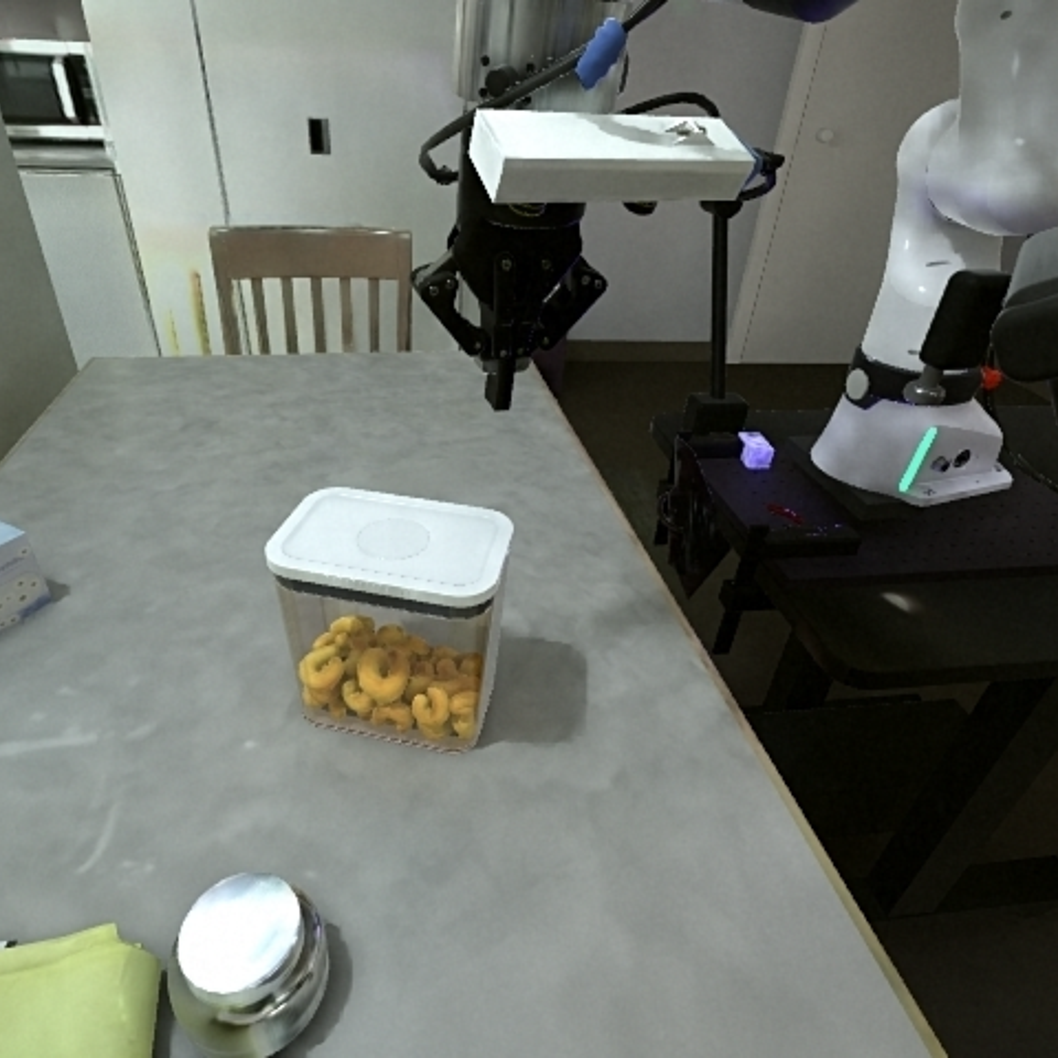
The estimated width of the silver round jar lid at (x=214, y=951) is 2.4 inches.
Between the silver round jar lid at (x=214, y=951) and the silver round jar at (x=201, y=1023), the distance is 1.2 inches.
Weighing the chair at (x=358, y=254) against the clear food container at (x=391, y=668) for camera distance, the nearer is the clear food container.
